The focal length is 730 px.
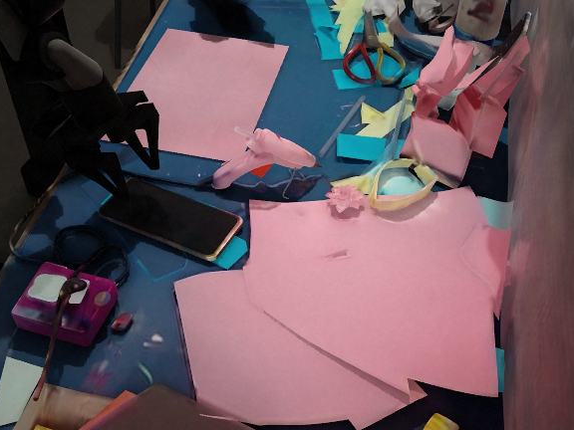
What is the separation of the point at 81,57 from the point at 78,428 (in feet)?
1.260

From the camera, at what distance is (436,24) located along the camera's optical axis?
124.4 centimetres

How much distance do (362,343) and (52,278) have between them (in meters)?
0.349

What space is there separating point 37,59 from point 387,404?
0.499 m

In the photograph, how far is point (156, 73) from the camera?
1146 millimetres

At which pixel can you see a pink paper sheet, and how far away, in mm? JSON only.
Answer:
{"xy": [223, 326], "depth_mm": 806}

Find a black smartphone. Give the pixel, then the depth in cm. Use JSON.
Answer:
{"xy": [152, 204], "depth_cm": 93.2}

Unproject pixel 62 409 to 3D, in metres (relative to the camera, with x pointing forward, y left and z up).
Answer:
(0.743, 0.227, -0.197)

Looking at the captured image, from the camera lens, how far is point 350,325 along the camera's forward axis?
79.8 centimetres

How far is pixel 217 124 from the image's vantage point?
1060mm

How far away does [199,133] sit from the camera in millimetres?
1046

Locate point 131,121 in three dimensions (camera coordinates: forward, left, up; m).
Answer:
(0.850, 0.180, 0.108)

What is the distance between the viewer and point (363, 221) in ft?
3.029

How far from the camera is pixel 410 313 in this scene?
80.7cm

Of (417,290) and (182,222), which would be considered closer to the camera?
(417,290)

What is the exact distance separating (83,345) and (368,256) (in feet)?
1.119

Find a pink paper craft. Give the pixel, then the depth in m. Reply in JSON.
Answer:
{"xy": [428, 92], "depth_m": 0.974}

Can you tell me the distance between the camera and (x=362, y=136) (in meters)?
1.047

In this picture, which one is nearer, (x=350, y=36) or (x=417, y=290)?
(x=417, y=290)

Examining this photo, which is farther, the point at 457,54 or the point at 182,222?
the point at 457,54
